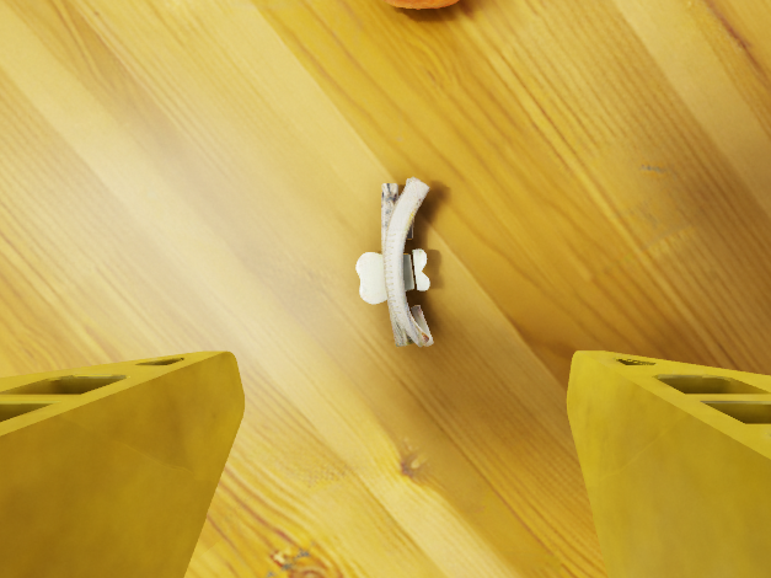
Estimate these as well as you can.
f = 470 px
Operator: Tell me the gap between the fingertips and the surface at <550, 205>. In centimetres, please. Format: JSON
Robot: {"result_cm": 9.3}
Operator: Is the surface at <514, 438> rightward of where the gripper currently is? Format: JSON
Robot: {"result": true}
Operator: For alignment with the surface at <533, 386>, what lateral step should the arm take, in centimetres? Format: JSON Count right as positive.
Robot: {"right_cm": 4.0}
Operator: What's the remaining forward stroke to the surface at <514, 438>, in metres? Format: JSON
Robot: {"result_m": 0.054}
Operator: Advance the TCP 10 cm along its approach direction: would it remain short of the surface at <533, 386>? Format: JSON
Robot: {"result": false}
